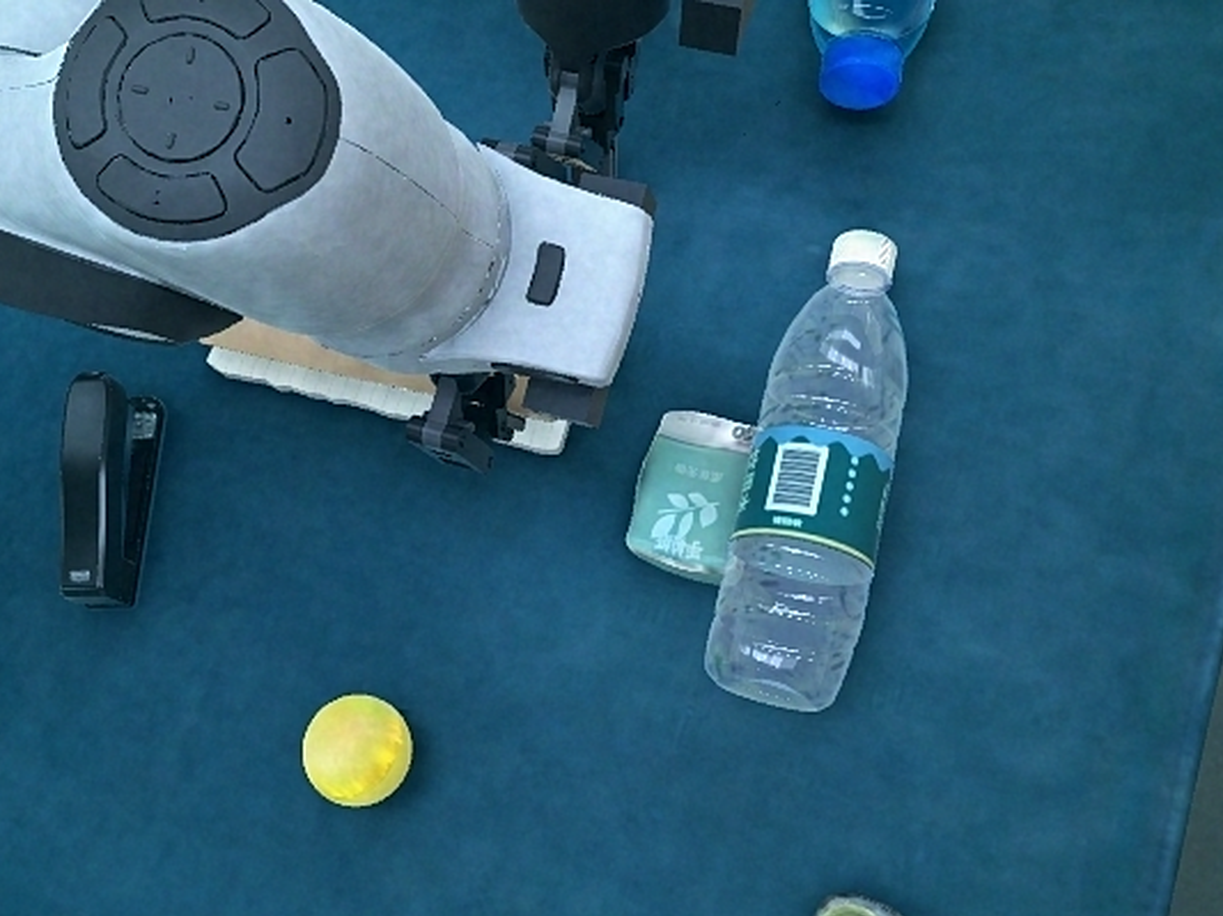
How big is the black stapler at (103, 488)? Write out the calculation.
Physical size ≈ 11.8 cm
Edges: (86, 605), (120, 383)
Size in the image = √((120 − 86)² + (605 − 383)²) = 225 px
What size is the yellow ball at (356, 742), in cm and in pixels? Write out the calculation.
Physical size ≈ 4.9 cm
Edges: (356, 696), (356, 805)
Size in the image = 805 − 696 = 109 px
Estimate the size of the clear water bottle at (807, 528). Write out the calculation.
Physical size ≈ 21.7 cm
Edges: (768, 704), (868, 261)
Size in the image = √((868 − 768)² + (704 − 261)²) = 454 px
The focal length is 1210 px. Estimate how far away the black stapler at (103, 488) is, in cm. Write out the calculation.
Depth = focal length × physical size / size in the image = 1210 × 11.8 / 225 = 63.5 cm
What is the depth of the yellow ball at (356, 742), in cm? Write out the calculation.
Depth = focal length × physical size / size in the image = 1210 × 4.9 / 109 = 54.4 cm
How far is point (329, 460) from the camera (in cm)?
66.1
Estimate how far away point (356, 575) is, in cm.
63.3
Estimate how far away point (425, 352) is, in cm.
42.2
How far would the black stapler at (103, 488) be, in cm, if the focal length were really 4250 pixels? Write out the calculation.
Depth = focal length × physical size / size in the image = 4250 × 11.8 / 225 = 222.9 cm
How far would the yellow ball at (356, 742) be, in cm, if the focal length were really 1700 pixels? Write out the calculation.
Depth = focal length × physical size / size in the image = 1700 × 4.9 / 109 = 76.4 cm
